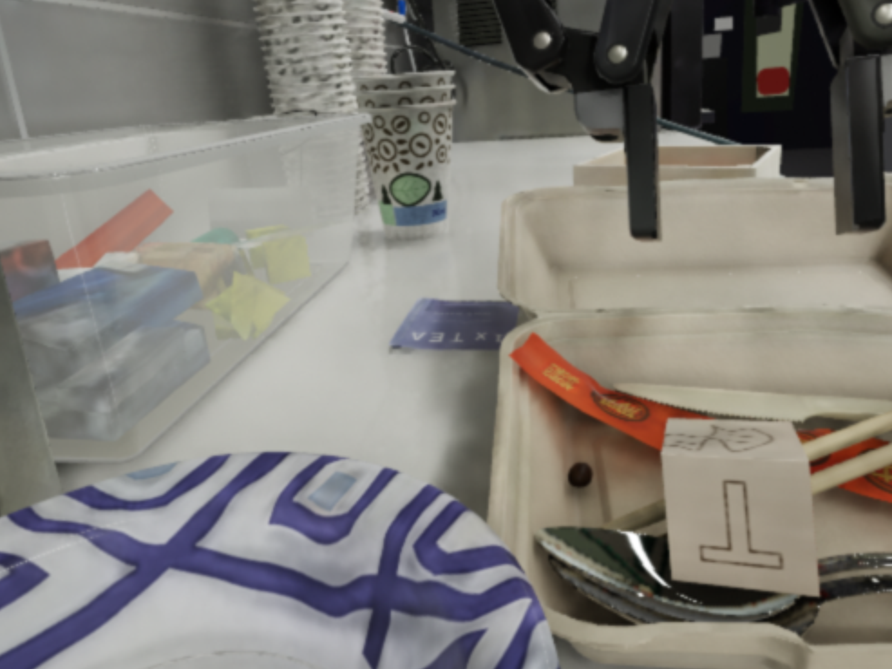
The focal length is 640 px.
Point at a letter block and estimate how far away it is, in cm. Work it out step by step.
Position in the image: (760, 534)
Opposite edges: (732, 419), (745, 589)
Span in pixels = sqrt((745 - 732)^2 + (589 - 419)^2) = 170 px
True span: about 3.9 cm
Depth = focal length * true span / span in pixels = 640 * 3.9 / 170 = 14.7 cm
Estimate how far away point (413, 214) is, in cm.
54.7
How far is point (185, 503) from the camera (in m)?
0.15
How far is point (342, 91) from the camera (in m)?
0.65
